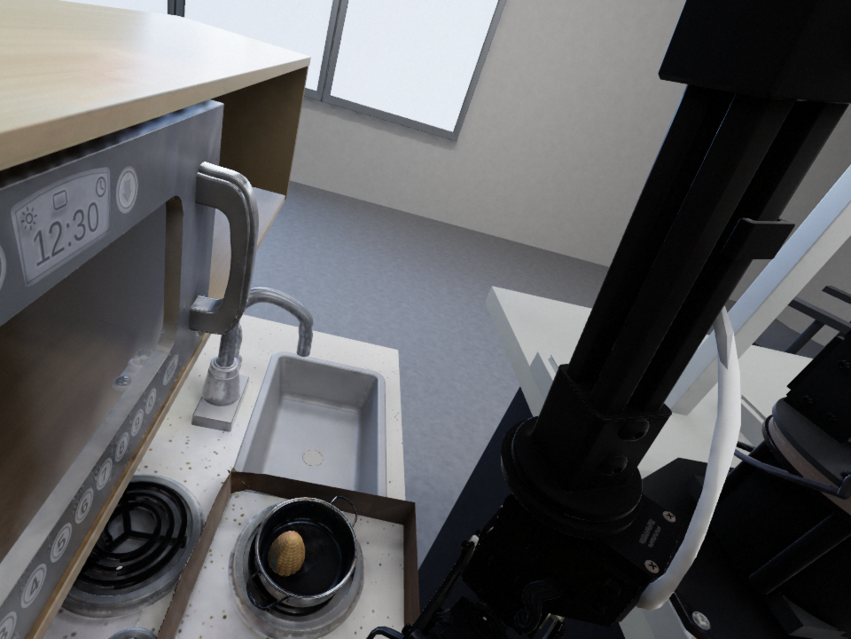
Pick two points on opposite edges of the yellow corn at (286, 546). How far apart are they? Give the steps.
Actual span ≈ 4.1 cm
Edges: (286, 531), (286, 575)
Apparent span = 575 − 531 = 44 px
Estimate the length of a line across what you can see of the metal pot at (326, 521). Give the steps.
Actual span ≈ 9.6 cm
Edges: (255, 554), (357, 551)
Apparent span = √((357 − 255)² + (554 − 551)²) = 102 px
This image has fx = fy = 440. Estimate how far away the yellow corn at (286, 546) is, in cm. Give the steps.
Depth = focal length × actual span / apparent span = 440 × 4.1 / 44 = 41.0 cm
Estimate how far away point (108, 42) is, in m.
0.226
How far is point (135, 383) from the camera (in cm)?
23.1
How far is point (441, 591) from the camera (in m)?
0.198
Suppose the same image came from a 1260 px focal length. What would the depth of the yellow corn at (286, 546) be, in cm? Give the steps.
Depth = focal length × actual span / apparent span = 1260 × 4.1 / 44 = 117.4 cm
